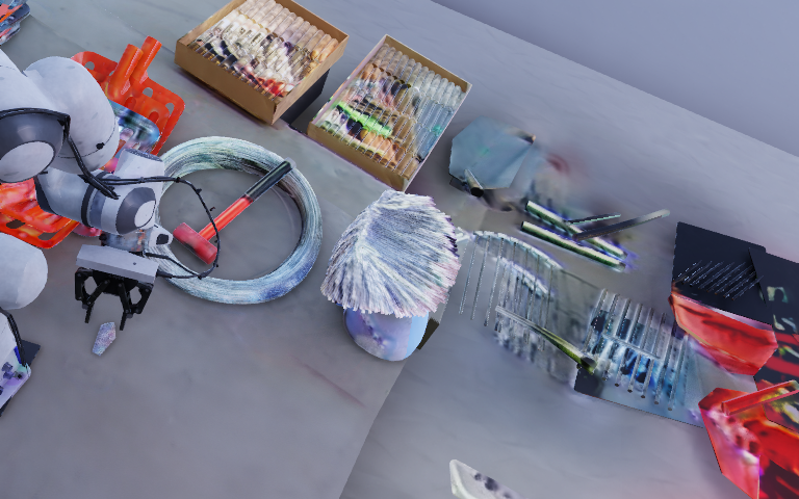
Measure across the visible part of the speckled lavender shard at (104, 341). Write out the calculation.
Actual span ≈ 7.1 cm
Endpoints: (100, 355), (111, 322)
Span in pixels = sqrt((111 - 100)^2 + (355 - 322)^2) = 35 px
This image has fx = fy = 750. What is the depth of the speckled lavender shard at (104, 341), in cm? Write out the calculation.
Depth = focal length * actual span / span in pixels = 750 * 7.1 / 35 = 152.1 cm
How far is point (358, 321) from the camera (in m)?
1.606
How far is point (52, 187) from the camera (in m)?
1.211
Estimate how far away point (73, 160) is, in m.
1.020
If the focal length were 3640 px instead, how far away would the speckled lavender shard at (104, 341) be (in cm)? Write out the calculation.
Depth = focal length * actual span / span in pixels = 3640 * 7.1 / 35 = 738.4 cm
